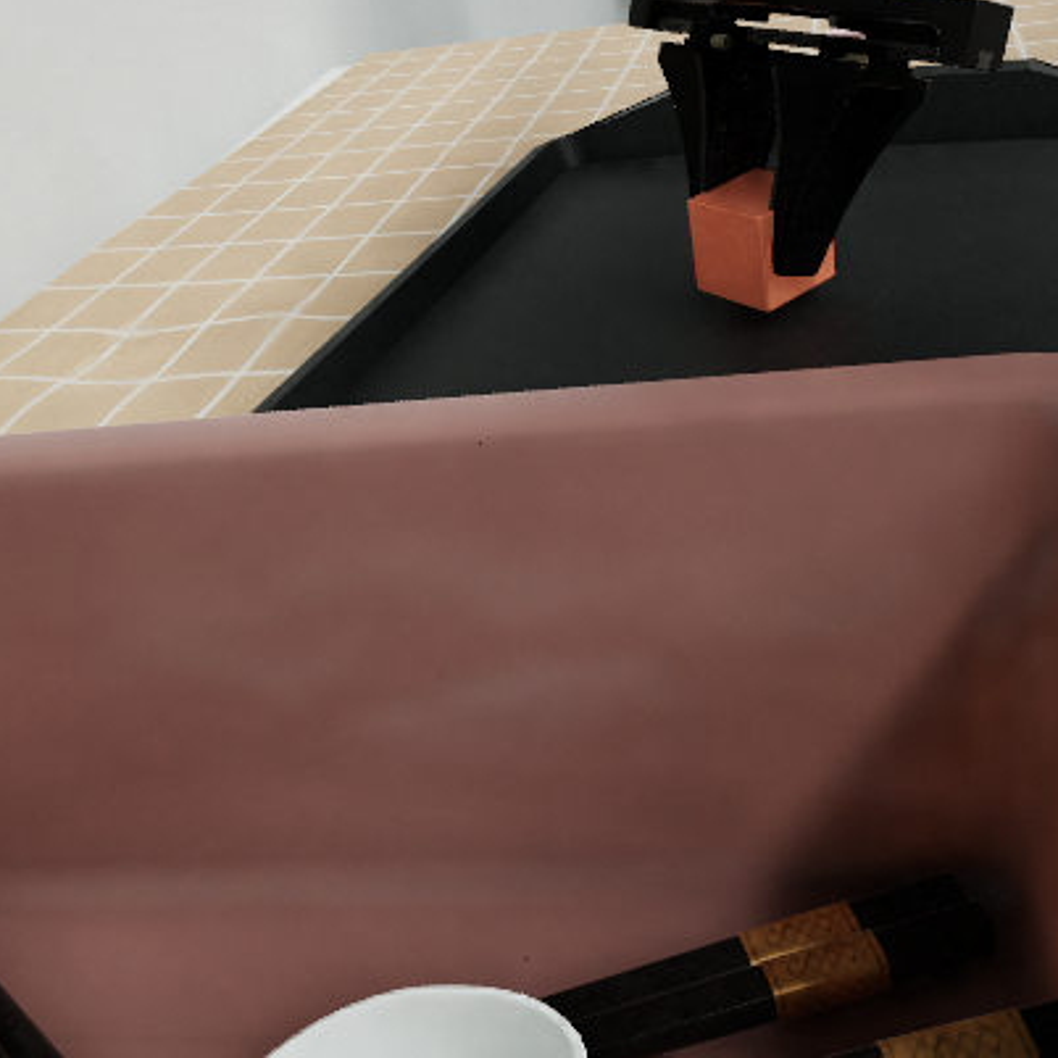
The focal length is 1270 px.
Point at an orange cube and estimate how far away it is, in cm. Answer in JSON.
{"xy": [730, 275], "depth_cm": 43.4}
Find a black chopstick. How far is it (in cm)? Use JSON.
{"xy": [911, 898], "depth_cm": 21.2}
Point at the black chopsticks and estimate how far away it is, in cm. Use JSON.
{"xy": [825, 969], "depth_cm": 20.3}
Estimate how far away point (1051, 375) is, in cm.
19.9
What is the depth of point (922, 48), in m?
0.380
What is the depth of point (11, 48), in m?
0.600
